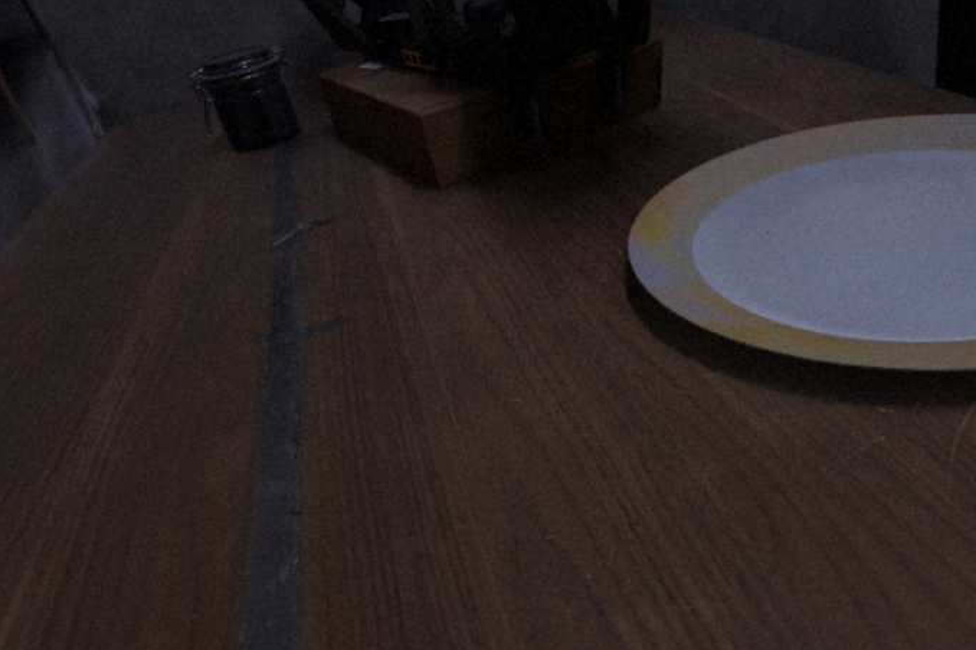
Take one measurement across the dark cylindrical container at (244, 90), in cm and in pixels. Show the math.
Actual size ≈ 10.6 cm
Edge pixels: (234, 50), (259, 149)
Size in pixels = √((259 - 234)² + (149 - 50)²) = 102 px
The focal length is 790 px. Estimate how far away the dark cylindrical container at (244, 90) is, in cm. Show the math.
Depth = focal length × actual size / size in pixels = 790 × 10.6 / 102 = 82.1 cm
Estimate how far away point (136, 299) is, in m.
0.53
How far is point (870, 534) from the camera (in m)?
0.24
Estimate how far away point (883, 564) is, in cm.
23.1
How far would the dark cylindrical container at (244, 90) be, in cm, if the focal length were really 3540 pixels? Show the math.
Depth = focal length × actual size / size in pixels = 3540 × 10.6 / 102 = 367.9 cm
